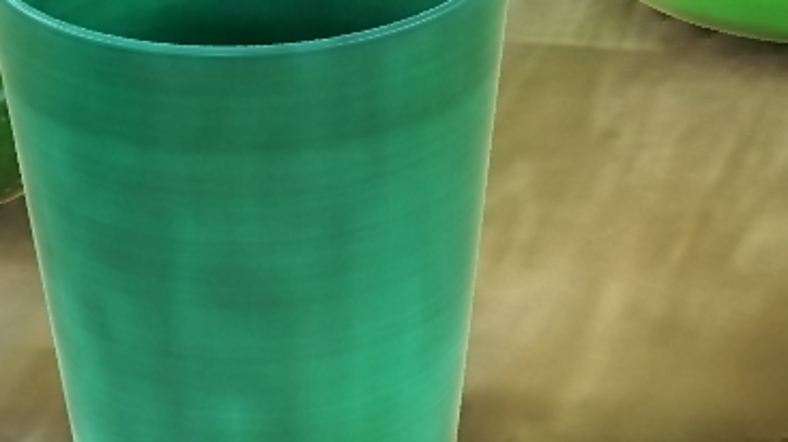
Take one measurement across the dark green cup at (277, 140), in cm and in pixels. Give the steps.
Physical size ≈ 6.6 cm
Opposite edges: (15, 140), (491, 140)
Size in pixels = 491 - 15 = 476 px
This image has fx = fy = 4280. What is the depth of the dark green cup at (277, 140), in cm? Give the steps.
Distance from the camera = focal length × physical size / size in pixels = 4280 × 6.6 / 476 = 59.3 cm
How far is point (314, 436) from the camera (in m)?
0.599
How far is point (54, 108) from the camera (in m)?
0.583
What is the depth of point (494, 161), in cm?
71.9
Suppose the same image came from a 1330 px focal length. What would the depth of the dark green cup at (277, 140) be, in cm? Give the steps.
Distance from the camera = focal length × physical size / size in pixels = 1330 × 6.6 / 476 = 18.4 cm
